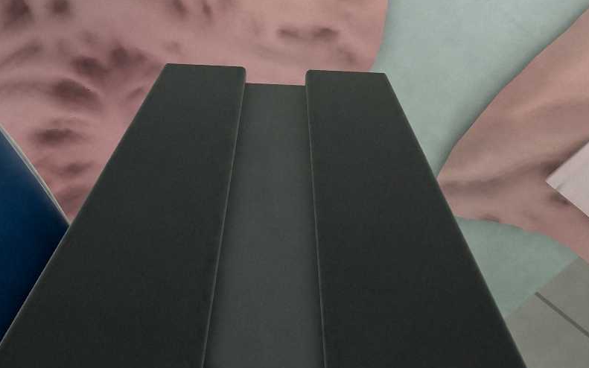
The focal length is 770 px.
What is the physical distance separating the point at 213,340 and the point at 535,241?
0.312 meters

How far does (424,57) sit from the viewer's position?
302mm

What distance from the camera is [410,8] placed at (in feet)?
0.967

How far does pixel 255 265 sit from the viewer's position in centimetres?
3.8

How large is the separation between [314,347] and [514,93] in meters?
0.275

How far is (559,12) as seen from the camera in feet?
0.935

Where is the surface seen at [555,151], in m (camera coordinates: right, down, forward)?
(0.098, -0.012, 0.290)

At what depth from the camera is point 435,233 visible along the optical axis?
4.0cm

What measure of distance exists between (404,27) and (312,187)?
263mm

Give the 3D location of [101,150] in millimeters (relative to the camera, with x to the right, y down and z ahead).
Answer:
(-76, -13, 306)

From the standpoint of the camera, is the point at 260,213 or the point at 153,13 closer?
the point at 260,213

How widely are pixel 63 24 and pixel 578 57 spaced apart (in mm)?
184

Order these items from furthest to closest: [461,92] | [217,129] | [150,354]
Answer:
[461,92] > [217,129] > [150,354]

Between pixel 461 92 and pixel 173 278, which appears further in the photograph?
pixel 461 92

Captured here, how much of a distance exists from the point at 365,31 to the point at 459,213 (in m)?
0.085

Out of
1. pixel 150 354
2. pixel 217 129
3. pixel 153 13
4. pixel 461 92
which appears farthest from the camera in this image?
pixel 461 92

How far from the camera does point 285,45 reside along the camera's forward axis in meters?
0.289

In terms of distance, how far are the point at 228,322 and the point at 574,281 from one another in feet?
4.022

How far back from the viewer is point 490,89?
0.302m

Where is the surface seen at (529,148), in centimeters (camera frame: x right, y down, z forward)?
(8.8, -1.3, 29.1)

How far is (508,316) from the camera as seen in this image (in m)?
1.221

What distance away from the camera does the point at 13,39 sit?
283mm

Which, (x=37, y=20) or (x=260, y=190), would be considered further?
(x=37, y=20)
